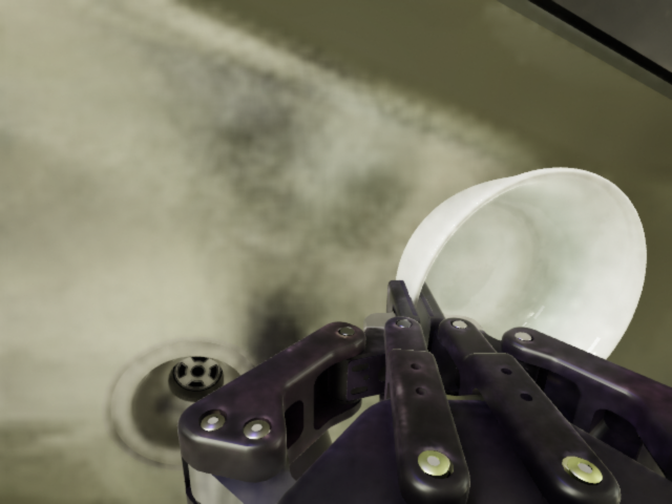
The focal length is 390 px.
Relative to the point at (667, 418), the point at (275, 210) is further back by 18 centimeters.
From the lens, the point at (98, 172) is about 23 centimeters away.
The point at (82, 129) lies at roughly 22 centimeters from the camera.
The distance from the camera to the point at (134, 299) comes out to 26 centimeters.
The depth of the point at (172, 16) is 21 centimeters.
